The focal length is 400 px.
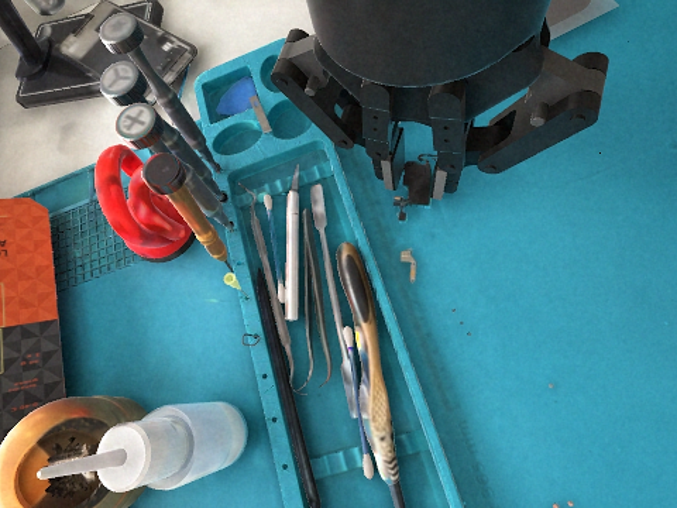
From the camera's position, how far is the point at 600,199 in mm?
245

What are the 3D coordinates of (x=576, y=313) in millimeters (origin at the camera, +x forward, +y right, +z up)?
(228, 127, -32)

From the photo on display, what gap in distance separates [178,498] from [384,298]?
0.170m

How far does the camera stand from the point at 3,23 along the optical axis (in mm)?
305

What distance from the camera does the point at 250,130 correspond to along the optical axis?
1.002ft

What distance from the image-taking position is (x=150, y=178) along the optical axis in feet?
0.495

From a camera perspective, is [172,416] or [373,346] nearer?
[172,416]

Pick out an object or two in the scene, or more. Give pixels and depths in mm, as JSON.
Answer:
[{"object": "black microscope", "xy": [69, 81], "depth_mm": 350}, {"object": "black phone module", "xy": [418, 181], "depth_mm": 251}, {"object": "grey screwdriver", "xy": [119, 31], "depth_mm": 171}, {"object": "toothbrush", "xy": [367, 337], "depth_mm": 230}, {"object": "white squeeze bottle", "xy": [220, 432], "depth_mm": 202}, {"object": "black spudger", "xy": [284, 376], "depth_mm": 236}]

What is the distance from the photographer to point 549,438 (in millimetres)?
213

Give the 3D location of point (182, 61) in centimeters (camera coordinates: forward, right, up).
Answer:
(32.7, -13.1, 16.1)

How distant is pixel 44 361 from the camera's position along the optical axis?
257 mm

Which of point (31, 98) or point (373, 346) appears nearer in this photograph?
point (373, 346)

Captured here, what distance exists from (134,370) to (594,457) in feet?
0.877

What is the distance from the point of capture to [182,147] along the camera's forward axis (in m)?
0.208

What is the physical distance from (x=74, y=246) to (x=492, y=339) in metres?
0.305

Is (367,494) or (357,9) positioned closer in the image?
(357,9)

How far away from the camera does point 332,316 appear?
0.820 ft

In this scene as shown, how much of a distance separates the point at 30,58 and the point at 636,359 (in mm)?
511
